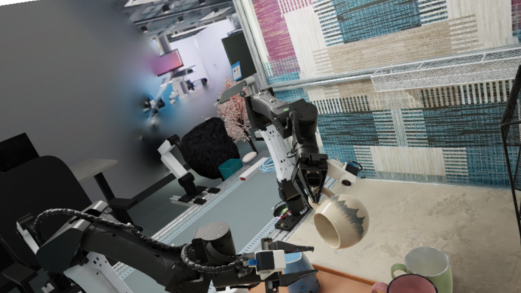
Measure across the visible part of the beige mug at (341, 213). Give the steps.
True span ≈ 11.1 cm
Opposite edges: (317, 230), (360, 201)
Apparent span = √((360 − 317)² + (230 − 201)²) = 52 px
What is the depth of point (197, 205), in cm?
148.4
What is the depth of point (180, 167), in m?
1.60
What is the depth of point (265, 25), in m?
1.29
